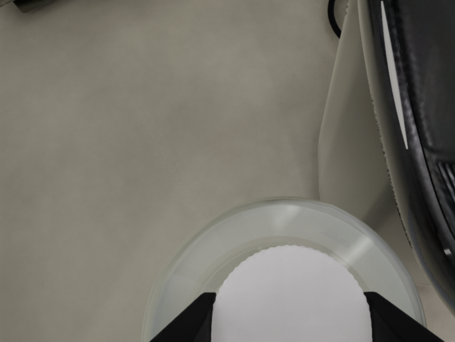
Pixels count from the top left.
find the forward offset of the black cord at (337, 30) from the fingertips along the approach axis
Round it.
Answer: 0.39 m
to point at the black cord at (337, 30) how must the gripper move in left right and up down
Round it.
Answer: Right by 0.06 m, up by 0.01 m
